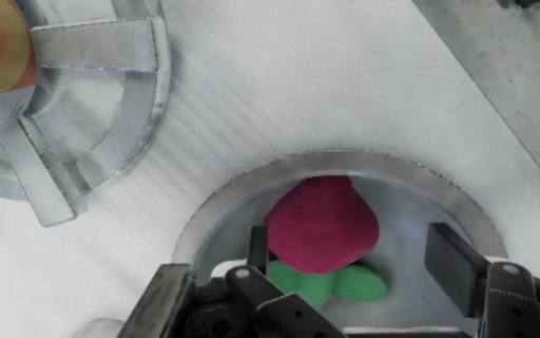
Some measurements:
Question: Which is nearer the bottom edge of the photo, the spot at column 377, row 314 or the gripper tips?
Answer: The spot at column 377, row 314

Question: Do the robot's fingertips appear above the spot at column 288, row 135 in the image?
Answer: No

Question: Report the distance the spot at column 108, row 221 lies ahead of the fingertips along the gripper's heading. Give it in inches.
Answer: 0.3

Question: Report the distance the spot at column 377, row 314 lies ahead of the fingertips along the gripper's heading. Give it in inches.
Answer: 1.9

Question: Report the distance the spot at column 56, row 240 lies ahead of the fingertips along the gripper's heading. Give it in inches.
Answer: 0.4

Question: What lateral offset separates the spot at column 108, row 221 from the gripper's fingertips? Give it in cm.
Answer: 11.2 to the left

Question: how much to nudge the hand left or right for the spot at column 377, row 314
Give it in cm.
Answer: 3.4 to the right

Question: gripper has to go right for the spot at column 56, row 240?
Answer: No

